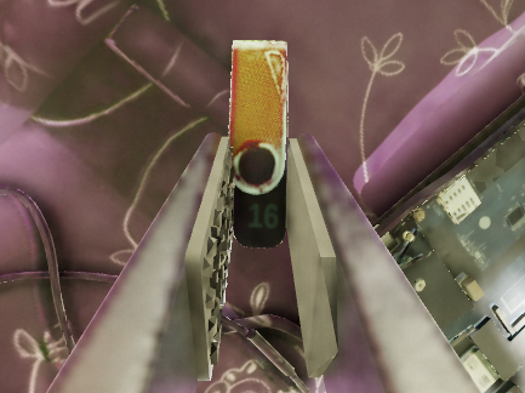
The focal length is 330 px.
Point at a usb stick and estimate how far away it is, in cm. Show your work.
Position in the image: (263, 183)
Opposite edges: (256, 247), (259, 40)
Size in the image = √((259 - 256)² + (247 - 40)²) = 207 px
True size ≈ 6.0 cm
Distance = focal length × true size / size in the image = 330 × 6.0 / 207 = 9.6 cm
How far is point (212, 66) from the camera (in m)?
0.143
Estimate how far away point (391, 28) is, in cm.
15.7
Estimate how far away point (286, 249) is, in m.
0.159
